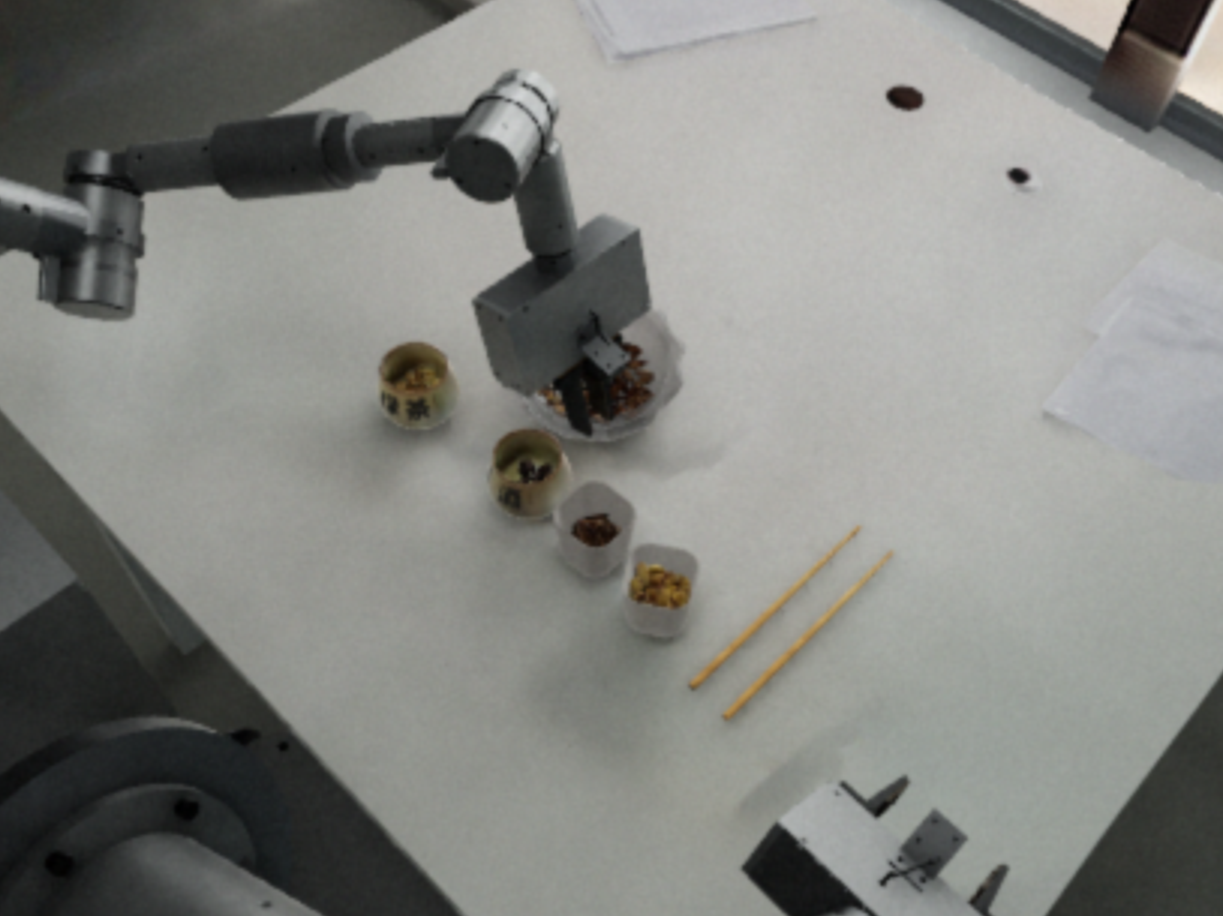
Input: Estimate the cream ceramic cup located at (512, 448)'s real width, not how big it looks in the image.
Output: approx. 7.6 centimeters
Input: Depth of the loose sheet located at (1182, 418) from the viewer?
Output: approx. 124.9 centimeters
